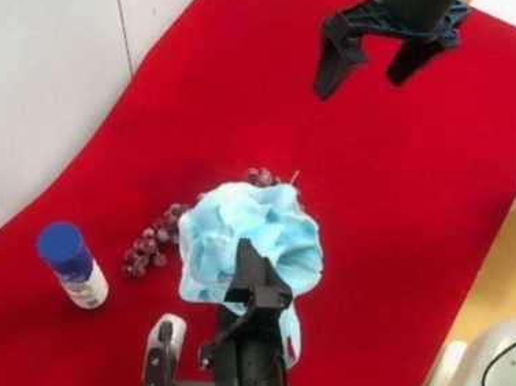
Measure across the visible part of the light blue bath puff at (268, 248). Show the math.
Physical size ≈ 14.7 cm
Opposite edges: (180, 250), (320, 247)
Apparent size = √((320 − 180)² + (250 − 247)²) = 140 px
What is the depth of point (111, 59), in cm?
82.7
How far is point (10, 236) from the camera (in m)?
0.77
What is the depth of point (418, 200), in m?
0.79
